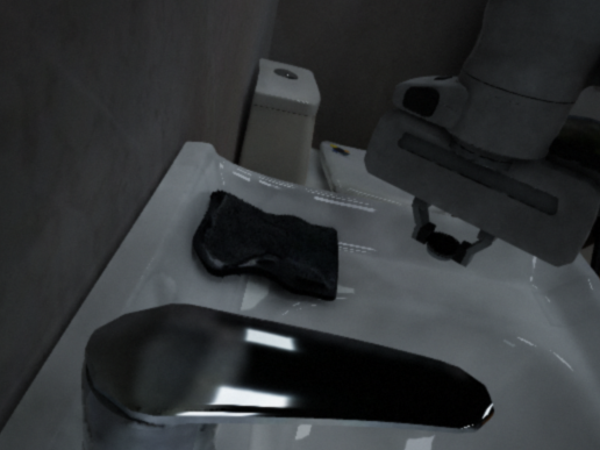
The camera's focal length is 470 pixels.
depth difference (point column 226, row 177 farther than the dark towel at column 237, row 229)	0.095 meters
depth to the tap at column 255, row 369	0.128 meters
distance between the tap at column 255, row 369 and the dark towel at column 237, row 229	0.311 meters
